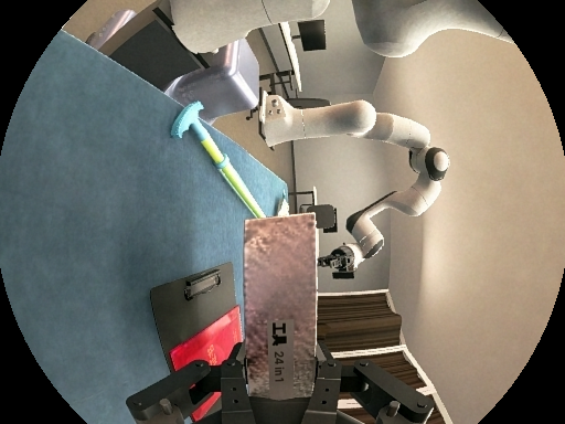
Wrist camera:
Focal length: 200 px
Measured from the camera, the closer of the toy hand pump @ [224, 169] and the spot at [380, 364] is the toy hand pump @ [224, 169].
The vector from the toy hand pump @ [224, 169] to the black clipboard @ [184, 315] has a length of 0.25 m.
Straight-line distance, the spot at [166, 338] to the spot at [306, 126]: 0.67 m.
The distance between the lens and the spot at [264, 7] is 0.18 m.
